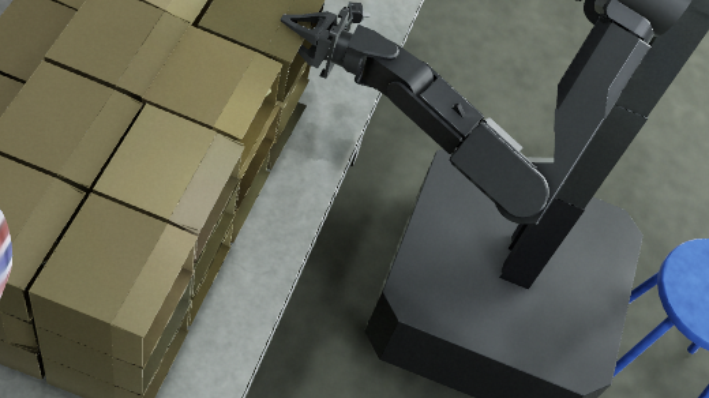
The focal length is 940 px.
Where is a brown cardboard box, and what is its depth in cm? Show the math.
Position in the image: (229, 14)
Edges: (212, 0), (299, 46)
Span in the image = sqrt((299 - 212)^2 + (46 - 0)^2) = 98 px
Physical span: about 16.1 cm
Distance = focal length * physical span / span in the image = 940 * 16.1 / 98 = 154.4 cm
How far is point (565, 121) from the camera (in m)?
1.48
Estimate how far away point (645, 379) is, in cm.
263.4
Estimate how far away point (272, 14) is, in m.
1.55
